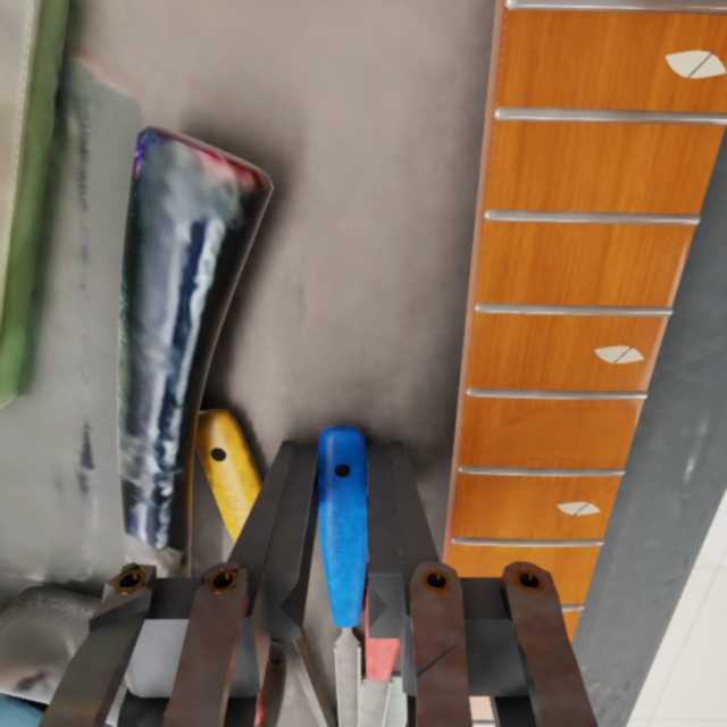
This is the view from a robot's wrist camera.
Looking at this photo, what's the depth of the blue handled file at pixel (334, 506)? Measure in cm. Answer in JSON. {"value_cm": 15.8}
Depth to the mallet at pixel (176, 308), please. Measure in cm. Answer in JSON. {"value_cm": 11.3}
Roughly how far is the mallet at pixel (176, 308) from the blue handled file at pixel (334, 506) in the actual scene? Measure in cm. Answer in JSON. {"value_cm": 8.5}
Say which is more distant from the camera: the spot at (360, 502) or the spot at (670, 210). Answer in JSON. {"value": "spot at (360, 502)"}
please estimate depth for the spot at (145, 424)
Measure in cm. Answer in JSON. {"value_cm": 12.6}
